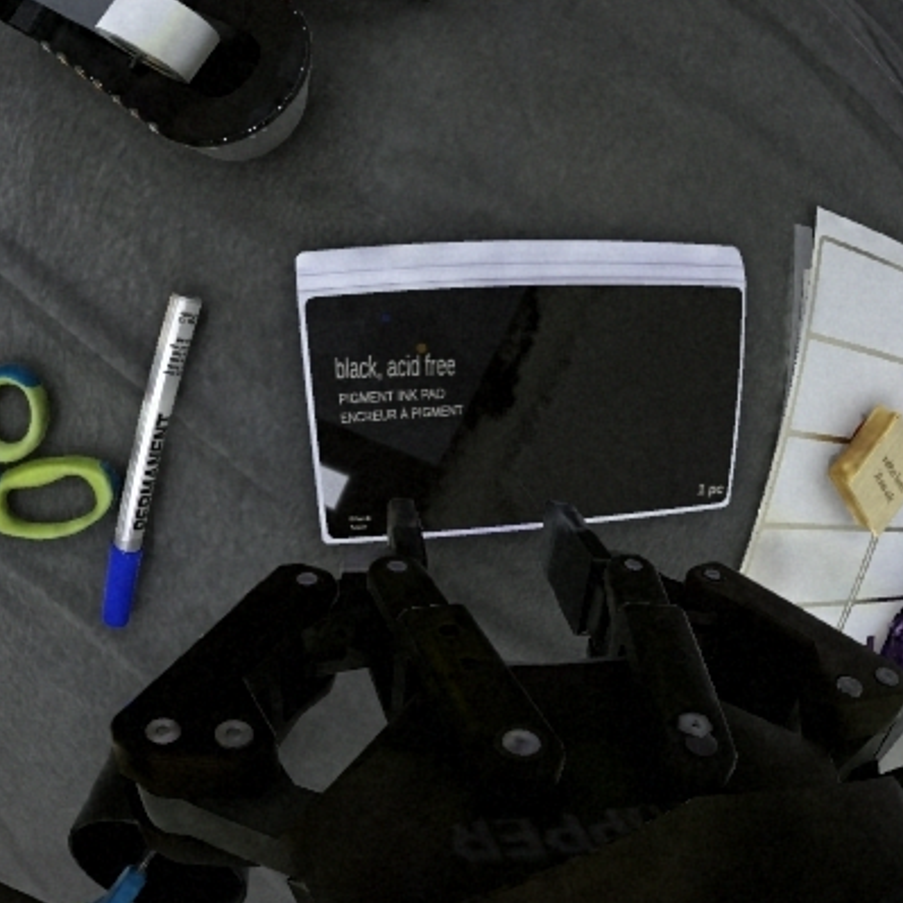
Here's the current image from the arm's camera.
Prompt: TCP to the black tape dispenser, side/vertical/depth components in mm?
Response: 130mm to the left, 174mm up and 44mm forward

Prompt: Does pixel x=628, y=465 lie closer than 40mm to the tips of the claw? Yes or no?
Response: no

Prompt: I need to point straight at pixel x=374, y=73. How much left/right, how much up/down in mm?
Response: 29mm to the left and 155mm up

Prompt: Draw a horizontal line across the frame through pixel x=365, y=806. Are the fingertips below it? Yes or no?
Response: no

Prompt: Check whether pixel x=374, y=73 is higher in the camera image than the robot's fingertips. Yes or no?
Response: yes

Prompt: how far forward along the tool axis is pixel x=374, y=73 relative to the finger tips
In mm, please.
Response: 93mm

